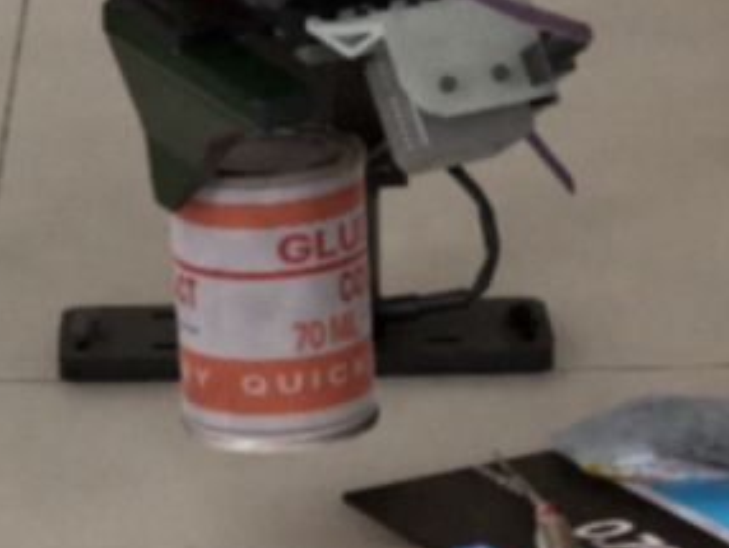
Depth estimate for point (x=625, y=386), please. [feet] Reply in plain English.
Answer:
It's about 5.9 ft away.
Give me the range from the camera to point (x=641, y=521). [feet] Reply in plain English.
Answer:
Close to 5.4 ft.
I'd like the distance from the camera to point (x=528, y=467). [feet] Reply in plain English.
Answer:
That's 5.5 ft.
